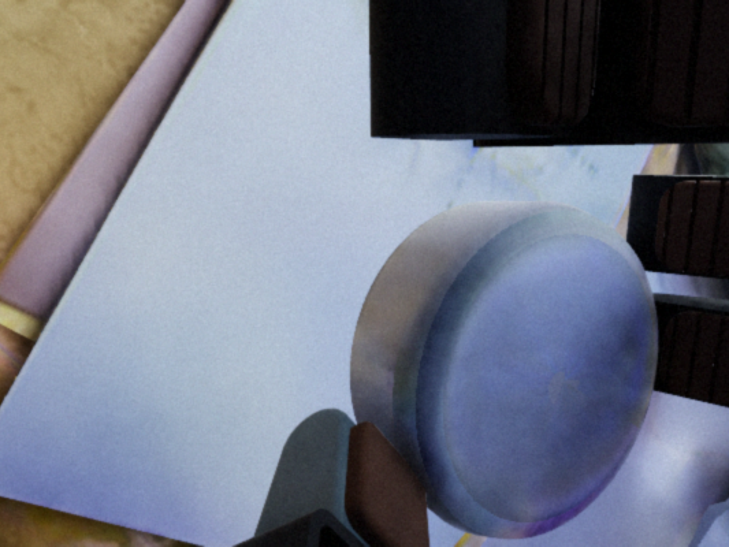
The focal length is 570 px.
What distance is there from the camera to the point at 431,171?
23.5 centimetres

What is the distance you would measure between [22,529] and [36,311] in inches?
2.91

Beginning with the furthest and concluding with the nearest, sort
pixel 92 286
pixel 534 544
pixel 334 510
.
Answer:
pixel 534 544
pixel 92 286
pixel 334 510

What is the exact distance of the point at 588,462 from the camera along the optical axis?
4.24 inches

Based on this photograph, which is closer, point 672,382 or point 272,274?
point 672,382

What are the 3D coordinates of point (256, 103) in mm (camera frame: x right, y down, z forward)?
(-37, -58, 194)

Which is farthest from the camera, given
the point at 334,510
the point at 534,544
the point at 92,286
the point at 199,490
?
the point at 534,544

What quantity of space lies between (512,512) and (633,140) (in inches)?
2.68

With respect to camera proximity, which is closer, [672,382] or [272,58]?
[672,382]

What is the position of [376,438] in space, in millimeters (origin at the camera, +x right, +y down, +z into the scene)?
(2, 25, 87)

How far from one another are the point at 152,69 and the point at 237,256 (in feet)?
0.22

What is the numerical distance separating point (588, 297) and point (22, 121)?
16.8 centimetres

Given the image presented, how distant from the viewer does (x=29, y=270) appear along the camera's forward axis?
17.5 cm

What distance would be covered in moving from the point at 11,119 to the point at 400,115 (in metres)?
0.17

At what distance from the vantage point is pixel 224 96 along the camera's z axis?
189 millimetres

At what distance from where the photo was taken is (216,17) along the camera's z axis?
190 mm

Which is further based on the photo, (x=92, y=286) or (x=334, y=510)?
(x=92, y=286)

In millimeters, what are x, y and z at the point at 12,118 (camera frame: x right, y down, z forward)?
(-106, -47, 171)

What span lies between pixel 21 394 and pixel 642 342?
6.75 inches

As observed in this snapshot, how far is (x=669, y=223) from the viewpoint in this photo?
4.36 inches

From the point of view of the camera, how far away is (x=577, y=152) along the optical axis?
0.27 meters

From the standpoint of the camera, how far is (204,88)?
0.18 meters

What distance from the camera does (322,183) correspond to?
21.1 centimetres
